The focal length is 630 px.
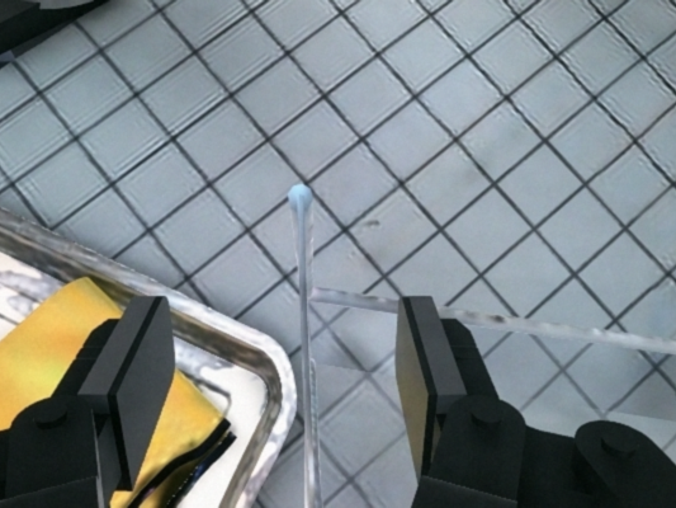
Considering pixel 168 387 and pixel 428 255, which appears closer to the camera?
pixel 168 387

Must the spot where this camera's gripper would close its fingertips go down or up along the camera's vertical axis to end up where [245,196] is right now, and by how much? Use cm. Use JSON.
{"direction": "up", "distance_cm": 5.6}

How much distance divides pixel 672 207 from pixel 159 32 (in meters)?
0.356

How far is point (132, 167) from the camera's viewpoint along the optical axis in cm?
39.1

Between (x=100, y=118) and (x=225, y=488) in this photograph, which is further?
(x=100, y=118)

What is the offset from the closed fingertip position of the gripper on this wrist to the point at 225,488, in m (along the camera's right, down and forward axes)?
(-0.053, 0.115, 0.217)

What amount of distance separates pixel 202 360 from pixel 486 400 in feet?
0.948

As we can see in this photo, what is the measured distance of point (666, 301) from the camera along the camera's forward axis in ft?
1.326

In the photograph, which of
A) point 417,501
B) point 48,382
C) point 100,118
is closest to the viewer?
point 417,501

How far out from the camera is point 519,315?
0.394m

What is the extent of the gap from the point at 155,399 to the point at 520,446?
7.4cm

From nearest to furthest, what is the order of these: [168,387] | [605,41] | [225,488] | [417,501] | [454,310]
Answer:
[417,501] → [168,387] → [454,310] → [225,488] → [605,41]

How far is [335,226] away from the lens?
0.395 m

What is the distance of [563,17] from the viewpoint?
0.438 meters

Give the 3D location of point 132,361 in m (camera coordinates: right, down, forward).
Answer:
(-0.038, 0.020, 0.113)

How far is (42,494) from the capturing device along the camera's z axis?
77 mm

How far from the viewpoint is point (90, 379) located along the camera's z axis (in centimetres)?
10.8

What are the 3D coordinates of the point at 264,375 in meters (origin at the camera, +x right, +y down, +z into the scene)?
(-0.043, 0.071, 0.368)

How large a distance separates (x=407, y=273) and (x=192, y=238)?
0.136m

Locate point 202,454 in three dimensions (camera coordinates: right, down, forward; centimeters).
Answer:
(-7.4, 11.0, 34.2)

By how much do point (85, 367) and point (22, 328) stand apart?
0.251 m

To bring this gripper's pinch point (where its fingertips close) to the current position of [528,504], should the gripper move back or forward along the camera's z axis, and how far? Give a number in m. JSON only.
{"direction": "back", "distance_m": 0.044}

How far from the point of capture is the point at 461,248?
399mm

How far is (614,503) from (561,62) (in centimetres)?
39.8

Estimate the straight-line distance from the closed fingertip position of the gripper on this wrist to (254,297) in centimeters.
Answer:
24.5

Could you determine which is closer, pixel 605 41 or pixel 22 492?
pixel 22 492

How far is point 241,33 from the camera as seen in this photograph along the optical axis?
0.415 metres
